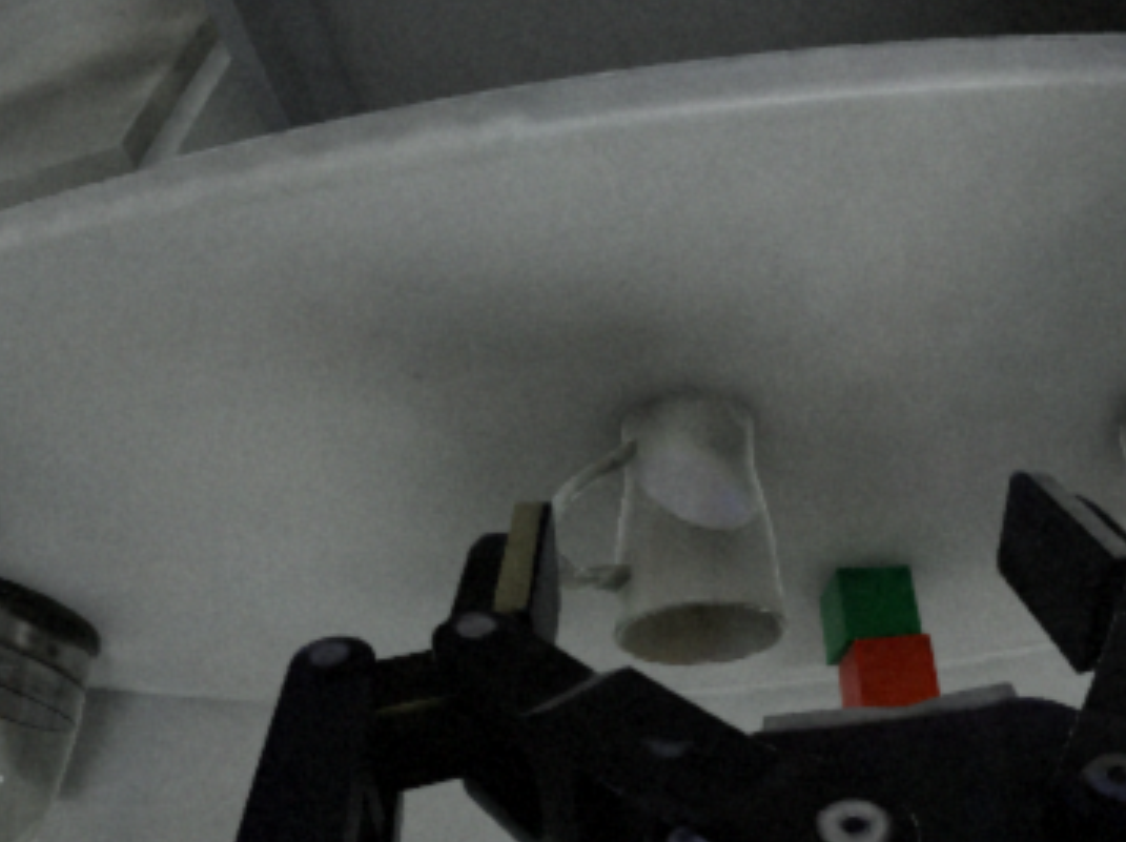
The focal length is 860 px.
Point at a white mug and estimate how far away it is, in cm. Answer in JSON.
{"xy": [714, 569], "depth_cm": 31.5}
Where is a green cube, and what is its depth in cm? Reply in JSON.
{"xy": [868, 597], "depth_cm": 50.2}
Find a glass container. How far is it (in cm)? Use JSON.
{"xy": [4, 711], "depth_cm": 52.5}
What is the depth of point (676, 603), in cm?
30.7
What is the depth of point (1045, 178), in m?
0.281
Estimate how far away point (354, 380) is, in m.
0.372
